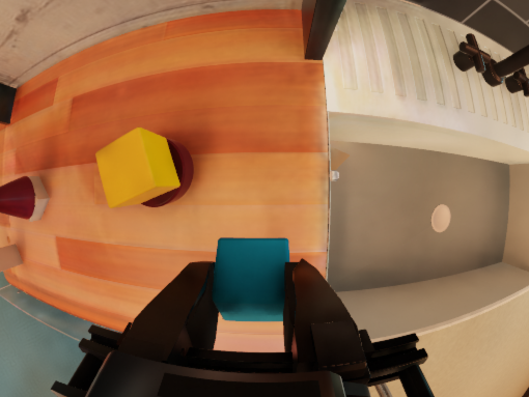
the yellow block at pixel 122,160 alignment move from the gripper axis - 5.9 centimetres to the left, 4.8 centimetres up
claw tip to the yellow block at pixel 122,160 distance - 7.7 centimetres
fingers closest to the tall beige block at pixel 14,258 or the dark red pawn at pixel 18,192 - the dark red pawn
